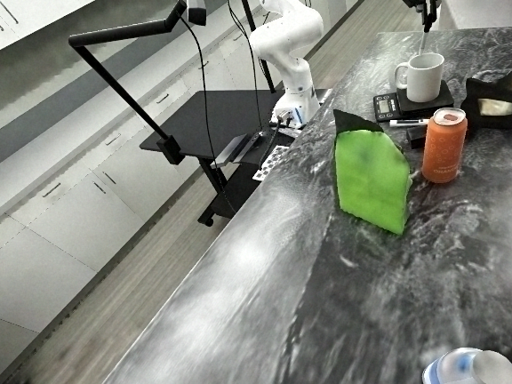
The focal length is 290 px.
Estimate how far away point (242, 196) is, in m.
1.88
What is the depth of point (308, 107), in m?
1.16
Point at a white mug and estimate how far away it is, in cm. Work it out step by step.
Location: (428, 75)
Edge pixels: (393, 77), (441, 77)
Size in the image = 441 − 393 = 48 px
True size ≈ 12.3 cm
Depth = focal length × true size / size in the image = 290 × 12.3 / 48 = 74.3 cm
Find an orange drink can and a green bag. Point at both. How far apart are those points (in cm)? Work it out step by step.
Orange drink can: pixel (438, 135), depth ≈ 54.6 cm
Green bag: pixel (365, 191), depth ≈ 57.4 cm
Difference in the image plane ≈ 16.5 cm
Depth difference = 57.4 − 54.6 = 2.8 cm
Distance = √(difference in the image plane² + depth difference²) = √(16.5² + 2.8²) = 16.7 cm
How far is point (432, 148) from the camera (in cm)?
57.5
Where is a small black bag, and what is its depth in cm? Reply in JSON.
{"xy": [493, 98], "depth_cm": 64.4}
